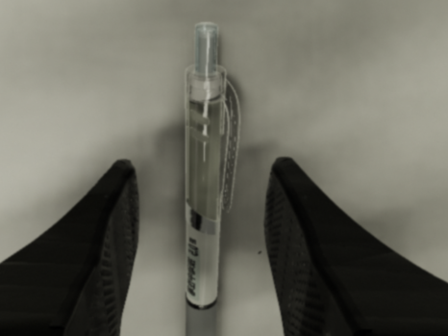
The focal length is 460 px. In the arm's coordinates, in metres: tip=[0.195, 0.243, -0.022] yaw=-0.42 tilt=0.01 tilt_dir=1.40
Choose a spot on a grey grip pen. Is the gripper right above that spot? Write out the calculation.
Grey grip pen: at (199, 201)
Spot straight below the gripper: (206, 168)
Gap right in the picture ~ -0.002 m
Gap up in the picture ~ -0.012 m
Picture right, in the arm's axes = (cos(yaw), sin(yaw)) = (cos(-0.42), sin(-0.42)) = (0.913, -0.408)
Picture up, in the arm's axes = (-sin(yaw), cos(yaw)) = (0.408, 0.913)
Move = gap right * picture right + gap up * picture up = -0.002 * (0.913, -0.408) + (-0.012) * (0.408, 0.913) = (-0.007, -0.010) m
Goal = tip + move = (0.195, 0.243) + (-0.007, -0.010) = (0.188, 0.233) m
Length of the move = sqrt((-0.007)**2 + (-0.010)**2) = 0.012 m
Lined up (within 0.02 m)? 0.012 < 0.02, so yes
